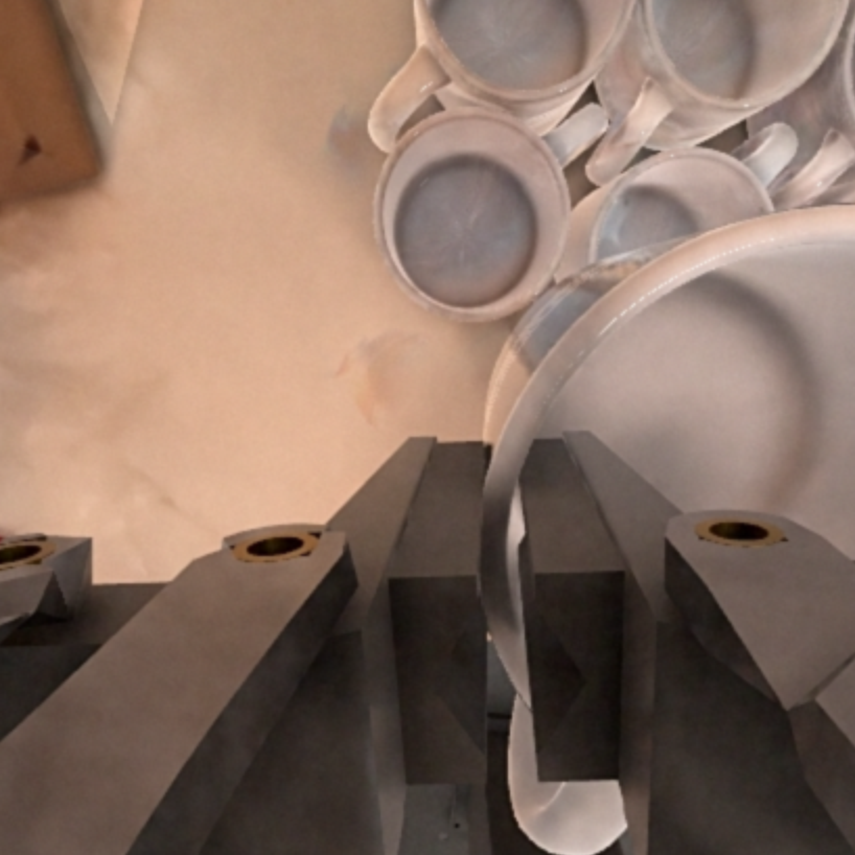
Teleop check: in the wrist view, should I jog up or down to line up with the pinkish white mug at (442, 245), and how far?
In end-effector coordinates, the vertical delta from the gripper's pointing axis to the pinkish white mug at (442, 245) is 5.5 centimetres up.
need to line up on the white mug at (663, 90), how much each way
To point right at the white mug at (663, 90), I need to shift 6.8 centimetres right and 11.0 centimetres up.
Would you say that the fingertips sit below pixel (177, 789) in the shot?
No.
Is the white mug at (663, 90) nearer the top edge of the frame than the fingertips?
Yes.
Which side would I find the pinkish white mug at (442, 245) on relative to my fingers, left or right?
The lateral correction needed for the pinkish white mug at (442, 245) is to the left.
